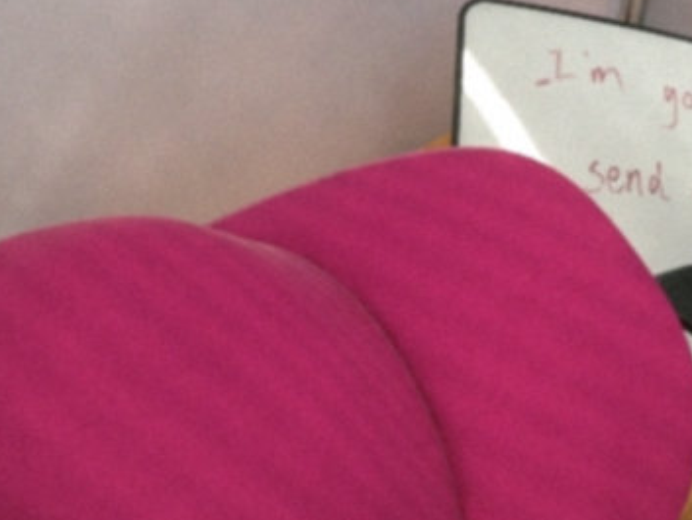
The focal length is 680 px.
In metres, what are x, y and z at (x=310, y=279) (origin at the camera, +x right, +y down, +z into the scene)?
(-0.009, 0.005, 0.165)

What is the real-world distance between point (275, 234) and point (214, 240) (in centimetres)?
5.4

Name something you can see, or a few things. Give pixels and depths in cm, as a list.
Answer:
- pink hat (208, 413): 11.3 cm

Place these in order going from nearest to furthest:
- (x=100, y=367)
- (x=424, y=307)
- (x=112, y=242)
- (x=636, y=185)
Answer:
1. (x=100, y=367)
2. (x=112, y=242)
3. (x=424, y=307)
4. (x=636, y=185)

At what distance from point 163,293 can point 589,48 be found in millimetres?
503

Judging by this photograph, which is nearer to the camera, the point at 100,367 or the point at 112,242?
the point at 100,367

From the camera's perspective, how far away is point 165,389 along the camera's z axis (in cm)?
11.3

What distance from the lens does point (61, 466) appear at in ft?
0.333

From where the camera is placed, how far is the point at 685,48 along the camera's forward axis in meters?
0.535

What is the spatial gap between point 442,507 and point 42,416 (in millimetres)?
89

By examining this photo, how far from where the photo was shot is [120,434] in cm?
10.7

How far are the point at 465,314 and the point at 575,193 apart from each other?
53mm

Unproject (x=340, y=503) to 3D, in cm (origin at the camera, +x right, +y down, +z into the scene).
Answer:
(-0.2, 4.3, 11.7)

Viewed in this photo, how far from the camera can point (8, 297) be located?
0.405ft

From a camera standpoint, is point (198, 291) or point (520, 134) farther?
point (520, 134)

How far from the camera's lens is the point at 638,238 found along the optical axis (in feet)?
1.638

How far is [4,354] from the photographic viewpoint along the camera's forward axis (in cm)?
11.1

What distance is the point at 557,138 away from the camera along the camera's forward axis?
514mm
